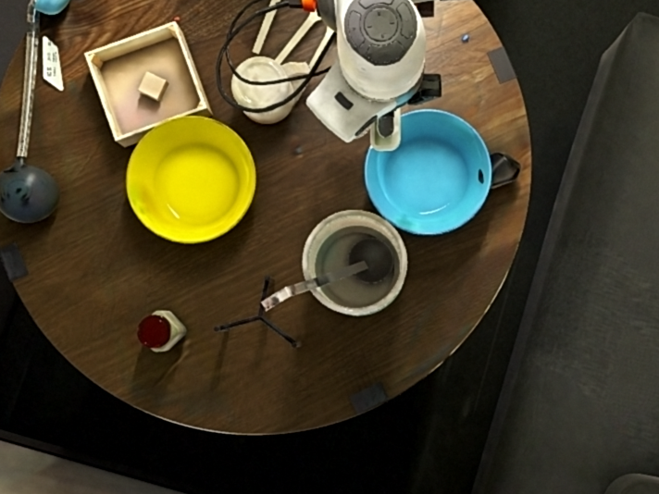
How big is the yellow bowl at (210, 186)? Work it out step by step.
True size ~ 17.7 cm
Opposite edges: (125, 179), (256, 179)
Apparent size = 256 - 125 = 131 px
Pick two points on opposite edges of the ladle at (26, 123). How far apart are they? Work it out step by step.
True size ~ 30.1 cm
Opposite edges: (26, 16), (26, 222)
Apparent size = 222 - 16 = 206 px
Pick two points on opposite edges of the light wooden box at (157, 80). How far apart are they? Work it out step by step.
True size ~ 13.6 cm
Opposite edges: (100, 101), (195, 67)
Apparent size = sqrt((195 - 100)**2 + (101 - 67)**2) = 101 px
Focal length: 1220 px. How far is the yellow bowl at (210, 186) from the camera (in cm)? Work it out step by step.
Distance = focal length * true size / apparent size = 1220 * 17.7 / 131 = 164.8 cm
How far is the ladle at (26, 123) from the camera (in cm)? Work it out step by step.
Distance = focal length * true size / apparent size = 1220 * 30.1 / 206 = 178.3 cm
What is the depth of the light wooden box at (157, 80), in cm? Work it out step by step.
Distance = focal length * true size / apparent size = 1220 * 13.6 / 101 = 164.3 cm
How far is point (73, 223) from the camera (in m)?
1.718
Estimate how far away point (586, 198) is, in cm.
248.2
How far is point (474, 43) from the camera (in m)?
1.784
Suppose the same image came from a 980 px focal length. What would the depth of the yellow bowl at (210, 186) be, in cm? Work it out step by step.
Distance = focal length * true size / apparent size = 980 * 17.7 / 131 = 132.4 cm
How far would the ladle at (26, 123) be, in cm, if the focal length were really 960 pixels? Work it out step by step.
Distance = focal length * true size / apparent size = 960 * 30.1 / 206 = 140.3 cm
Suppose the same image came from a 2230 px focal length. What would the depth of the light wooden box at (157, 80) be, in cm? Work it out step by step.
Distance = focal length * true size / apparent size = 2230 * 13.6 / 101 = 300.3 cm
